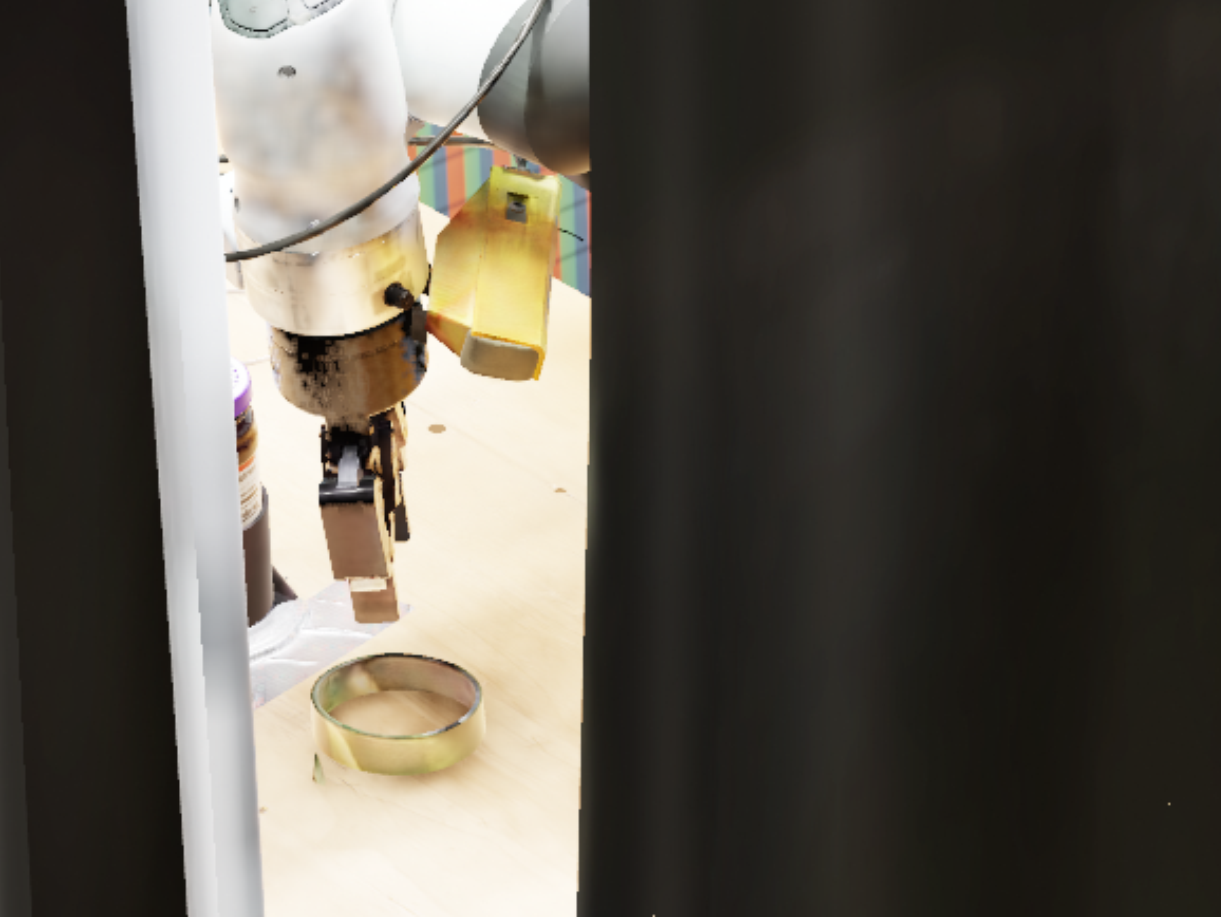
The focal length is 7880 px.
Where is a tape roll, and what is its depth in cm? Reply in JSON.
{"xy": [383, 675], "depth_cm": 384.9}
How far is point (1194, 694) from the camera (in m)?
3.37
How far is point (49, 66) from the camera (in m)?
3.12
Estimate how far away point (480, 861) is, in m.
3.72
